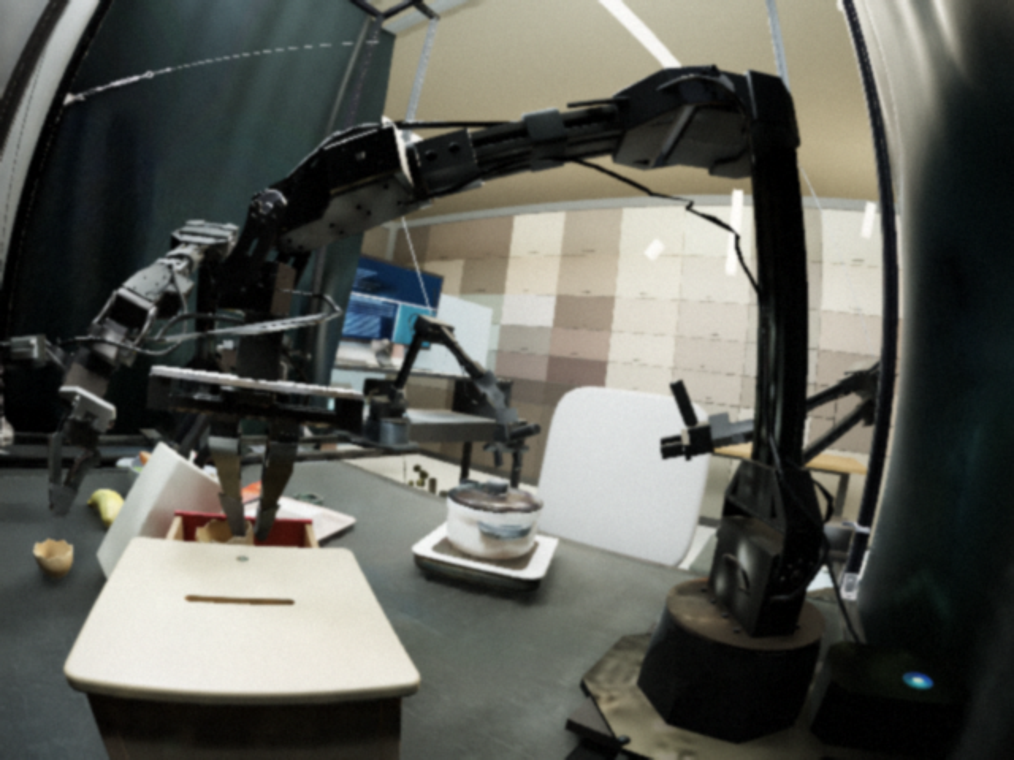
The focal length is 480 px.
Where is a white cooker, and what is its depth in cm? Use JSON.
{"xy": [433, 547], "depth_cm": 53.0}
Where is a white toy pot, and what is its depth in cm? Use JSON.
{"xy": [487, 539], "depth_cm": 50.6}
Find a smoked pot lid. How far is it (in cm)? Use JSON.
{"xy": [490, 501], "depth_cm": 52.0}
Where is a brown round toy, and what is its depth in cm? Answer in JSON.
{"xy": [54, 564], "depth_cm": 27.2}
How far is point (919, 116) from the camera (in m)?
0.30
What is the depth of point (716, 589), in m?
0.31
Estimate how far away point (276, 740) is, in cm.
14.5
